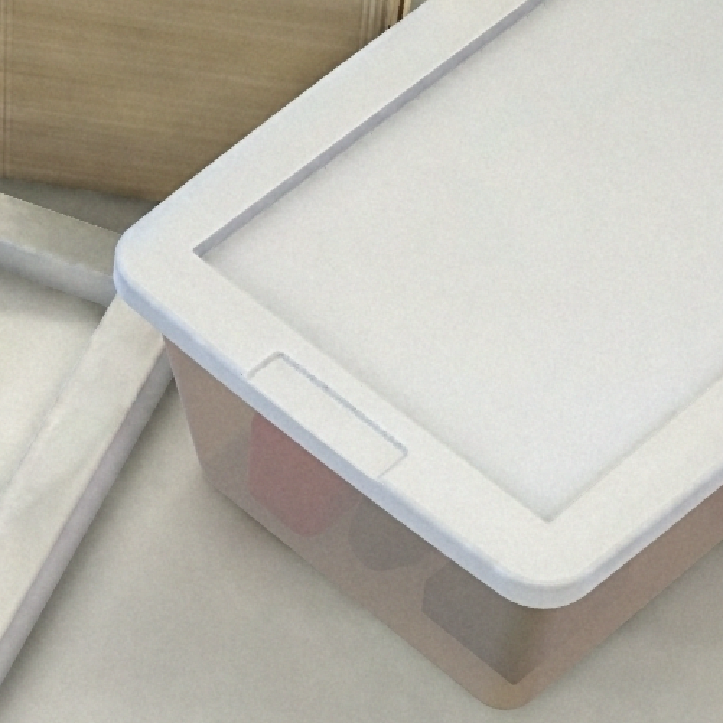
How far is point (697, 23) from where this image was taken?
155.5cm

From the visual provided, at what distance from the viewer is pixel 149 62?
1583mm

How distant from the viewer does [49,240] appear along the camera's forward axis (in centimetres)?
158.8

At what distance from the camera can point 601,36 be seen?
154.8 cm

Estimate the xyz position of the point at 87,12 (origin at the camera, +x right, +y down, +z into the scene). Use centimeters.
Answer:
(-9.7, -12.3, 156.7)

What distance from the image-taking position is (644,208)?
1.497m

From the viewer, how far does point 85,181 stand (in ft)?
5.369

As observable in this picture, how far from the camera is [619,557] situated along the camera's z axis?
140.1 cm

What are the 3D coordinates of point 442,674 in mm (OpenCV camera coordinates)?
(28, 107, 1513)

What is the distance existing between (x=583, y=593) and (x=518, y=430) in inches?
2.55

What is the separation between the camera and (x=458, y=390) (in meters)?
1.441
